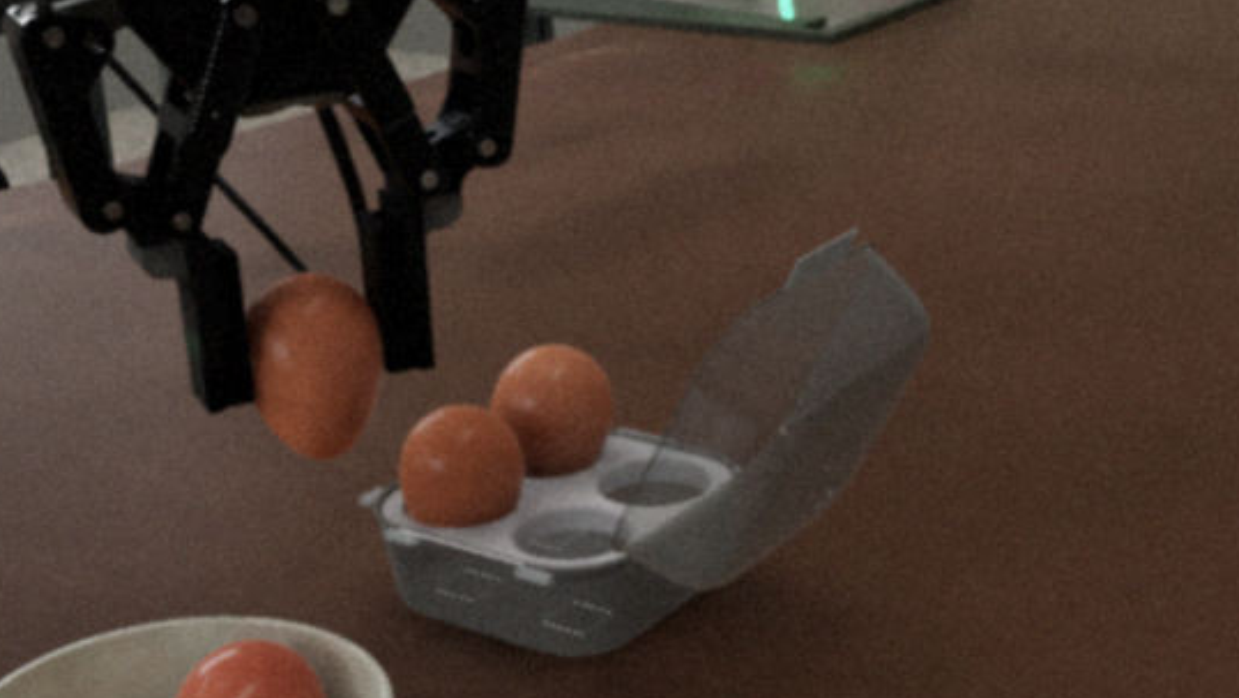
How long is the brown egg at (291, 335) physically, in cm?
The true length of the brown egg at (291, 335), not its pixel size, is 5.3 cm.
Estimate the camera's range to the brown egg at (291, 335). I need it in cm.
The z-distance from the camera to the brown egg at (291, 335) is 58.1 cm.
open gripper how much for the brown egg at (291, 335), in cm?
The physical width of the brown egg at (291, 335) comes out to 3.6 cm.
